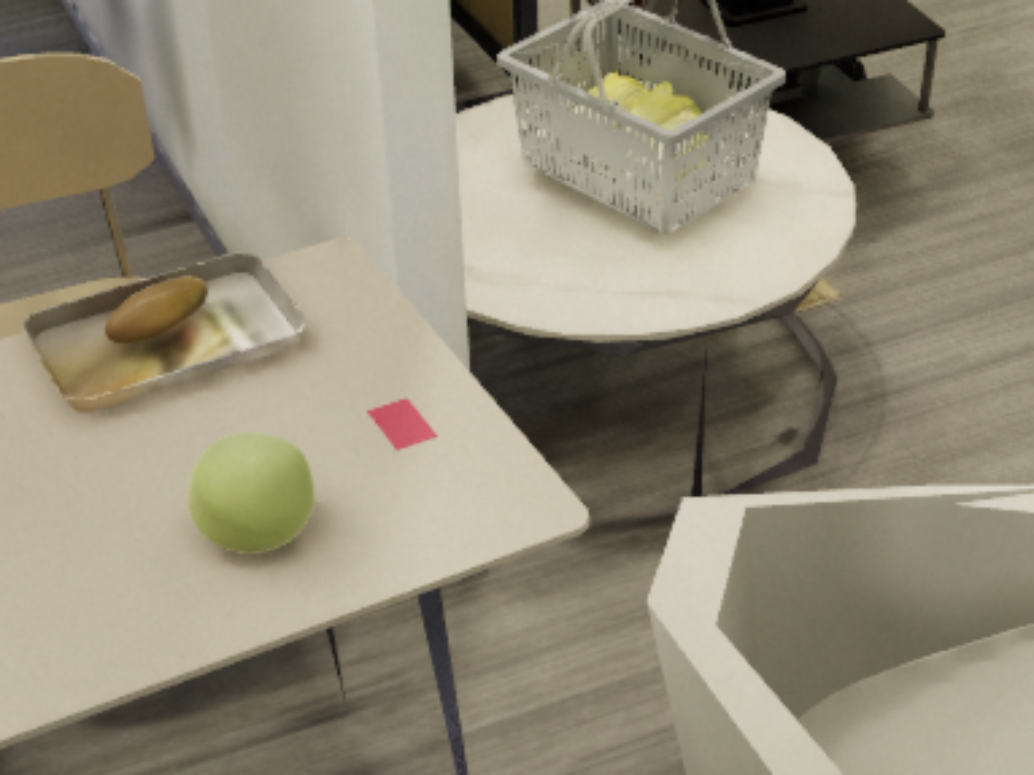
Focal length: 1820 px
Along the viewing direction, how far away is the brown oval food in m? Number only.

2.12

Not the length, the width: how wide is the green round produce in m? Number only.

0.13

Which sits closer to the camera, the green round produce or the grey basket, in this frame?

green round produce

